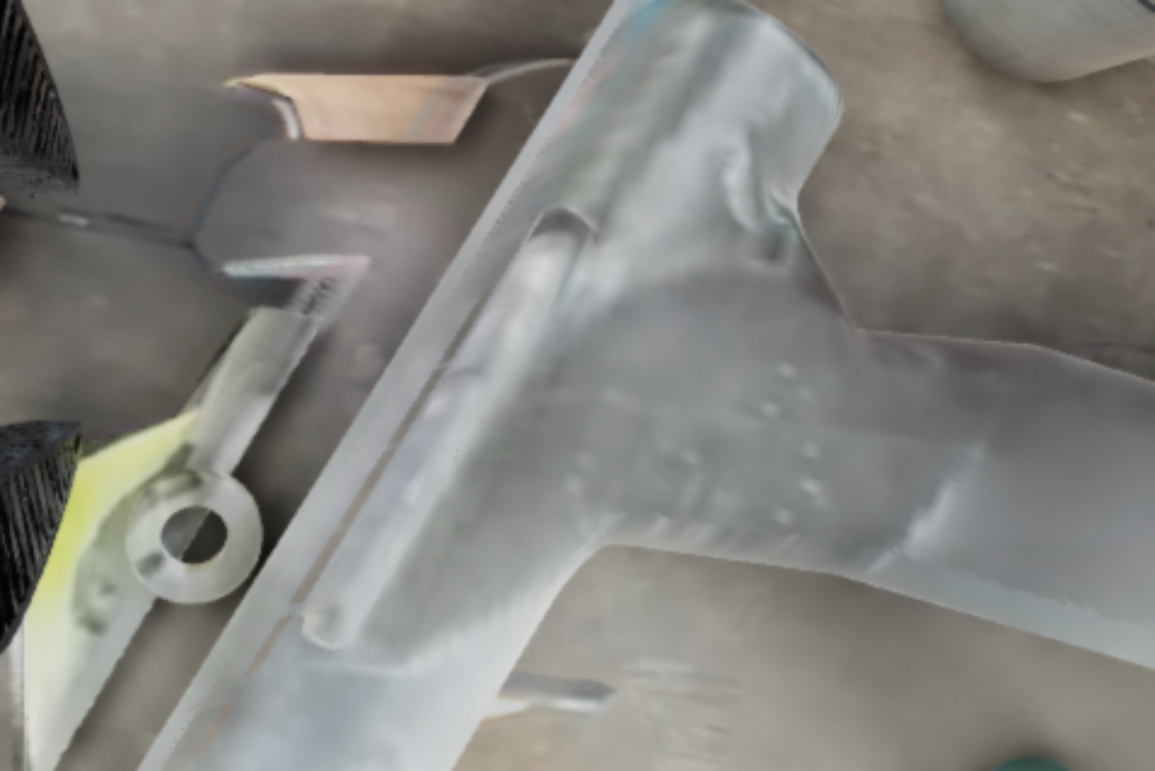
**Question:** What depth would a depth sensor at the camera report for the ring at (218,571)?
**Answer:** 0.220 m.

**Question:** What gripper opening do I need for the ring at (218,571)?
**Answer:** 0.028 m.

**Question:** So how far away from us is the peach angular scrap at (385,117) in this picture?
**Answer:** 0.228 m.

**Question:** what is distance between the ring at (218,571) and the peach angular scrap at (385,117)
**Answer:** 0.103 m.

